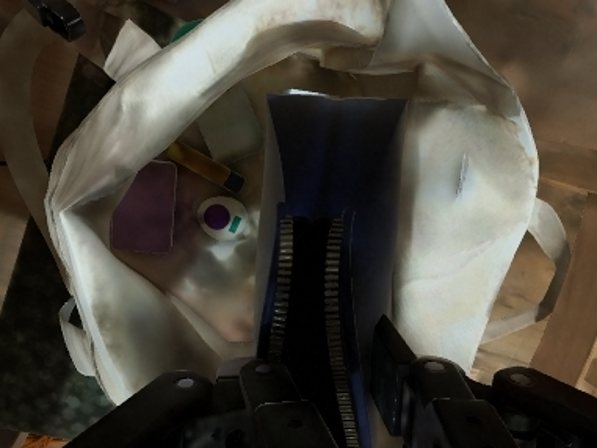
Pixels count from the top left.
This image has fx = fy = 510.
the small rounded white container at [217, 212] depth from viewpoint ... 0.425 m.
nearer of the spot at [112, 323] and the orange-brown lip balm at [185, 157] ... The spot at [112, 323].
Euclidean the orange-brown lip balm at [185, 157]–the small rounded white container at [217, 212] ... 0.052 m.
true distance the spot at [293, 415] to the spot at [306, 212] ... 0.056 m.
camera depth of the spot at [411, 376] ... 0.124 m.
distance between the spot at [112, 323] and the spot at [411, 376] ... 0.123 m.
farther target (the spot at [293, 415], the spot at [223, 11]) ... The spot at [223, 11].
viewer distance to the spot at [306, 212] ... 0.133 m.
